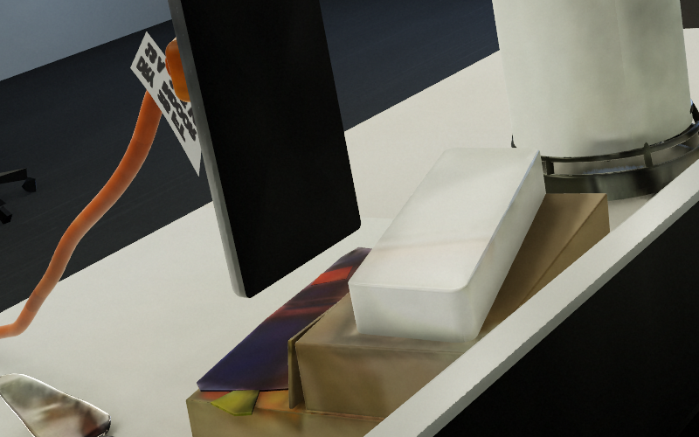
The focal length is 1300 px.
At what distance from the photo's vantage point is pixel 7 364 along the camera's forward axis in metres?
1.004

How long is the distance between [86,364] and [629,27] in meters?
0.509

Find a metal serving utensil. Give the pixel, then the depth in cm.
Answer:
(36, 405), 87.8 cm

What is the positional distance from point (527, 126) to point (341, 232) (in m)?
0.653

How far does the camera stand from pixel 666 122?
1.100m

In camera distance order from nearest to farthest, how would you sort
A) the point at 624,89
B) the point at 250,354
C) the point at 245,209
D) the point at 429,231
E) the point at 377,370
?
the point at 245,209, the point at 377,370, the point at 429,231, the point at 250,354, the point at 624,89

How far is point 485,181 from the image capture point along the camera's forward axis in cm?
82.5

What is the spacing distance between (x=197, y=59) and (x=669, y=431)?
426mm

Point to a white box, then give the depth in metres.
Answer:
(471,256), 0.709 metres

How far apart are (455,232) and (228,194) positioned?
318mm

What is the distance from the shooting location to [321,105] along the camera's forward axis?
0.487 metres

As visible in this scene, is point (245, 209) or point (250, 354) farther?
point (250, 354)

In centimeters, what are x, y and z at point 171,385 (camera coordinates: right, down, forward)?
(-12.5, 11.7, 91.2)

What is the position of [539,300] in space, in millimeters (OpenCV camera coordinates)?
(97, 42, 665)

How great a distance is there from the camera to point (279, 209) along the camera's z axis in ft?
1.541

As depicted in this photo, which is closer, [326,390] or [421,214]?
[326,390]

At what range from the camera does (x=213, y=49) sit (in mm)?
438

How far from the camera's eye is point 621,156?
1.095 meters

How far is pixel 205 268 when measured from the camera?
113.4 centimetres
